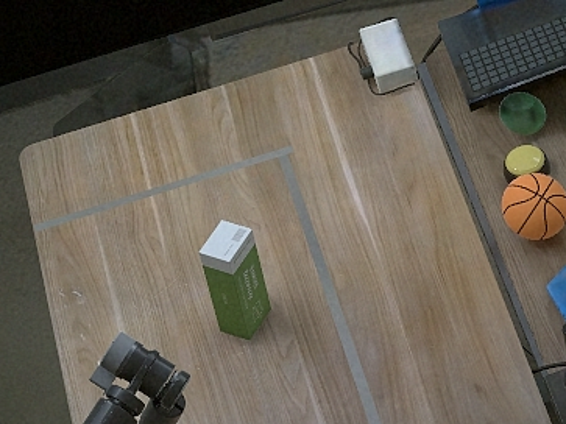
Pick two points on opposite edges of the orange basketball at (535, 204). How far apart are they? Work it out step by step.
True size ≈ 11.1 cm
Opposite edges: (535, 173), (535, 239)
Size in pixels = 239 - 173 = 66 px
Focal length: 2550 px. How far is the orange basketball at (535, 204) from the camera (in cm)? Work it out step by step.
Distance = focal length × true size / size in pixels = 2550 × 11.1 / 66 = 428.9 cm
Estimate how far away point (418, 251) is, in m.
4.285
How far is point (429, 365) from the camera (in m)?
4.110
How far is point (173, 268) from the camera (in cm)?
438.8
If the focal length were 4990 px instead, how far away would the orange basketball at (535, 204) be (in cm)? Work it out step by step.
Distance = focal length × true size / size in pixels = 4990 × 11.1 / 66 = 839.2 cm
